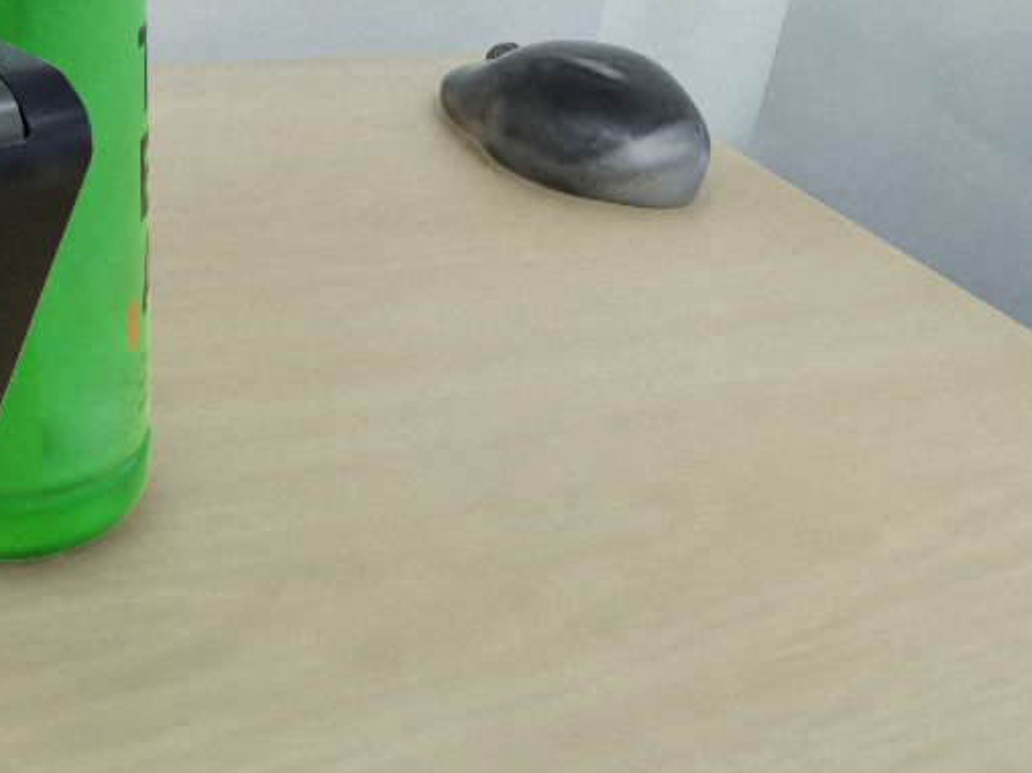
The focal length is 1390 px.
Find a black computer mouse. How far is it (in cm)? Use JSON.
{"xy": [627, 119], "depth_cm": 52.6}
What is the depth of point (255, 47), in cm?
73.2
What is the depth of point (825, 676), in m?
0.311
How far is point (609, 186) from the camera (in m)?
0.529
